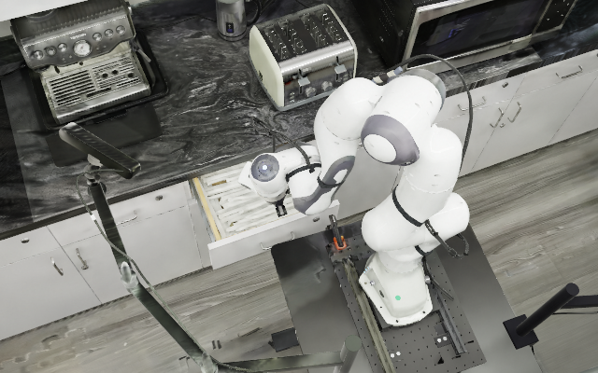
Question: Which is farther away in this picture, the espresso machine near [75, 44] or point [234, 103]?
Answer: point [234, 103]

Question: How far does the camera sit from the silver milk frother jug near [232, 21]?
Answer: roughly 2.00 m

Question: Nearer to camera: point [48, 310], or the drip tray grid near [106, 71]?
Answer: the drip tray grid near [106, 71]

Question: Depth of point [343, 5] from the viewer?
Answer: roughly 2.19 m

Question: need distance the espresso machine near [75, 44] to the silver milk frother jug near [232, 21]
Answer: roughly 0.54 m

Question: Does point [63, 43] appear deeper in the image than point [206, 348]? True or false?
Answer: false

